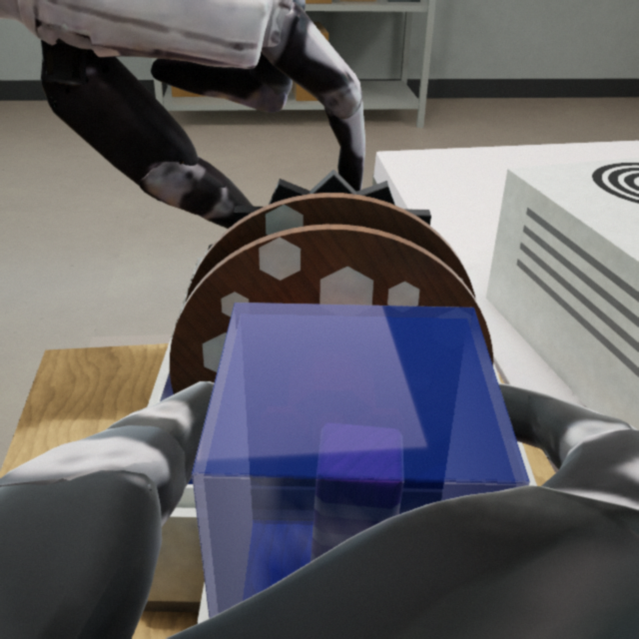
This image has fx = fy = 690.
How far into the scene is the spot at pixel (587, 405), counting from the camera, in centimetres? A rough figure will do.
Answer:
33 cm
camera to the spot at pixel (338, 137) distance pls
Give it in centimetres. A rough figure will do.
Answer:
27 cm
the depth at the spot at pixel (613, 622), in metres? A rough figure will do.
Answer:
0.06 m
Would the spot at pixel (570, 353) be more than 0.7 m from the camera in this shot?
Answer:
nope
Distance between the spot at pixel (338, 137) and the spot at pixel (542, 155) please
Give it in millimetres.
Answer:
438 mm
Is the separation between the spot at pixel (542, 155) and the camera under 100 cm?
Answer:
yep
